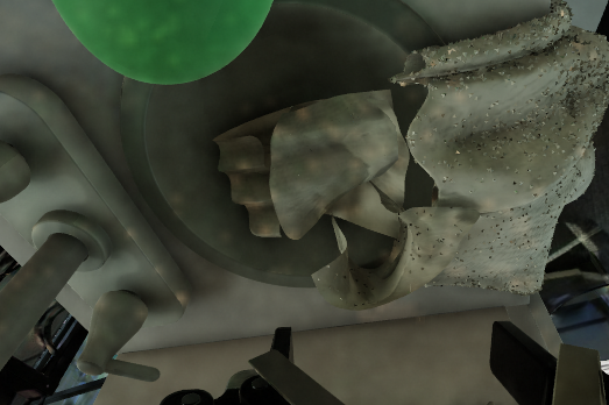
how far is the crumpled beige-grey towel at 481,144 off the gripper centerline, left or right?
a) 37 mm to the left
b) 37 mm to the right
b
how far is the spot at pixel 593,40 off the gripper centerline, left or right?
a) 83 mm to the left
b) 83 mm to the right
b
how far is the spot at pixel 216,149 off the gripper centerline, left or right?
a) 89 mm to the right
b) 89 mm to the left
b
fingertips to the crumpled beige-grey towel at 481,144, forward component along the gripper's pointing direction only (millimeters)?
9 mm
in gripper frame, up/down to the crumpled beige-grey towel at 481,144?
a) 78 mm up
b) 78 mm down
a
